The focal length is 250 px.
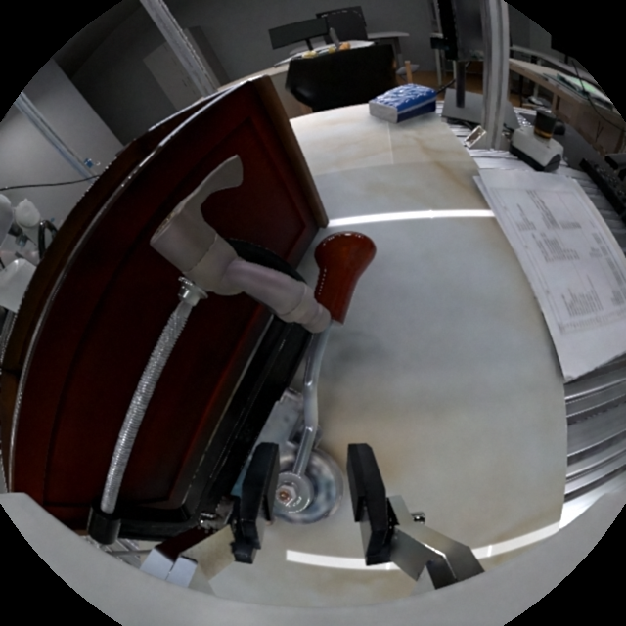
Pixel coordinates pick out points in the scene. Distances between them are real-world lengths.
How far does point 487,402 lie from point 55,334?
31.8 cm

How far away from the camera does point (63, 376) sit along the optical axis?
0.310ft

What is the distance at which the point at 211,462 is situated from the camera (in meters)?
0.179

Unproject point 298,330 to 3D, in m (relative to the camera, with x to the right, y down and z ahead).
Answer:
(-0.013, 0.016, 0.237)

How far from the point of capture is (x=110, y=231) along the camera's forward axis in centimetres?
10.6

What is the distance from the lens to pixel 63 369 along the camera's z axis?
94mm

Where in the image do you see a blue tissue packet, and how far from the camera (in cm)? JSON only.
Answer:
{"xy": [422, 102], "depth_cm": 35.2}

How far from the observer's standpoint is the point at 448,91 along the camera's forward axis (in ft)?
1.322

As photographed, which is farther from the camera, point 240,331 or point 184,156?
point 240,331

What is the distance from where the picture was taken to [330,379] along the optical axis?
0.230 m

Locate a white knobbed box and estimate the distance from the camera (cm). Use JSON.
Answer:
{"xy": [529, 152], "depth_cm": 24.3}

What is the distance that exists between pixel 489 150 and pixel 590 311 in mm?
316

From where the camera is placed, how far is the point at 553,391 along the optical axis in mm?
153

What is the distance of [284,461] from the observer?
0.613 feet

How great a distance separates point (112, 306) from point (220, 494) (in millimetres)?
194

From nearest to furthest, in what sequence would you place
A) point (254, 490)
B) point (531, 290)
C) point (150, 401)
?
1. point (254, 490)
2. point (150, 401)
3. point (531, 290)

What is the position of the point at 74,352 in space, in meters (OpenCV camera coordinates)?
(-0.142, 0.024, 0.101)

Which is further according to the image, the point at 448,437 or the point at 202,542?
the point at 448,437

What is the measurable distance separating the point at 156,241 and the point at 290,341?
0.506 ft
